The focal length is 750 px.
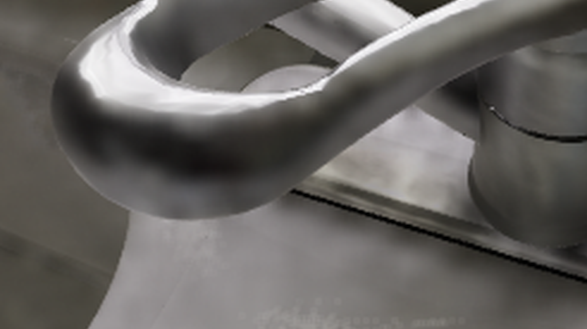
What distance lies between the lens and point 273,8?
11.5cm

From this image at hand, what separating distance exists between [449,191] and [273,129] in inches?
7.38

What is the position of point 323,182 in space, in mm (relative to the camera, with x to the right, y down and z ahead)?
(11, 6, 270)

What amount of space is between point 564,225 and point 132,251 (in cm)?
15.3

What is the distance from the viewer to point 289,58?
0.324 meters

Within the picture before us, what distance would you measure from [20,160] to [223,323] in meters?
0.259

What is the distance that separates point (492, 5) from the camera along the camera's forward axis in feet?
0.340

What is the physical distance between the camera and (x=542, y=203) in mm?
222

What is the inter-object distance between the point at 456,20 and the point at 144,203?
47 millimetres

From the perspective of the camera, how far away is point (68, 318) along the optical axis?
558 millimetres

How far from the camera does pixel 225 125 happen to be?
7.8cm

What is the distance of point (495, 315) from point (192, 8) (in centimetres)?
17.4

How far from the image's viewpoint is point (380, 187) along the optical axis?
0.868ft

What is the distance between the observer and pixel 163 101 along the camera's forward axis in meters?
0.079

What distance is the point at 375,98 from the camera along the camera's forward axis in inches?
3.49

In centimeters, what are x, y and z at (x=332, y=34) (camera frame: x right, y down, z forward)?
(1.1, -3.6, 20.7)

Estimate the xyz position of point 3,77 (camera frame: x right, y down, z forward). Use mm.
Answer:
(-147, -45, 387)
